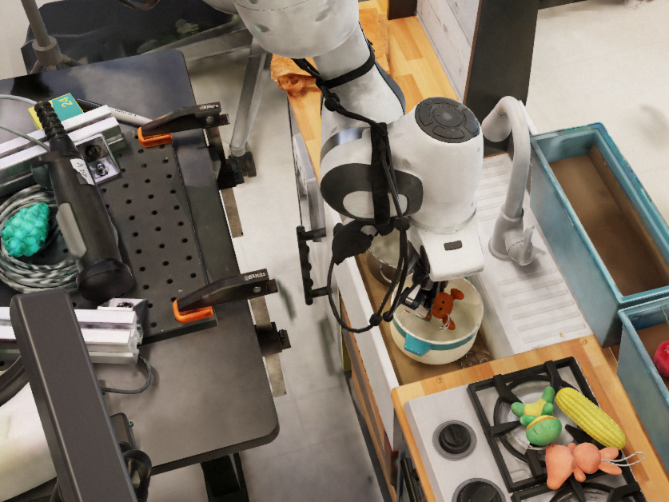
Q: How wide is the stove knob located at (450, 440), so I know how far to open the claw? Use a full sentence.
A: The span of the stove knob located at (450, 440) from edge to edge is 36 mm.
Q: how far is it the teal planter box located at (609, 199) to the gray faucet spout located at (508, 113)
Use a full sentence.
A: The teal planter box located at (609, 199) and the gray faucet spout located at (508, 113) sit about 166 mm from each other.
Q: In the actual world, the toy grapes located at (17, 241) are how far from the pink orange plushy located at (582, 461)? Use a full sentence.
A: As the crow flies, the toy grapes located at (17, 241) to the pink orange plushy located at (582, 461) is 650 mm.
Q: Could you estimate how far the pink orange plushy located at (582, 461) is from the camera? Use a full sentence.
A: The pink orange plushy located at (582, 461) lies at roughly 954 mm from the camera.
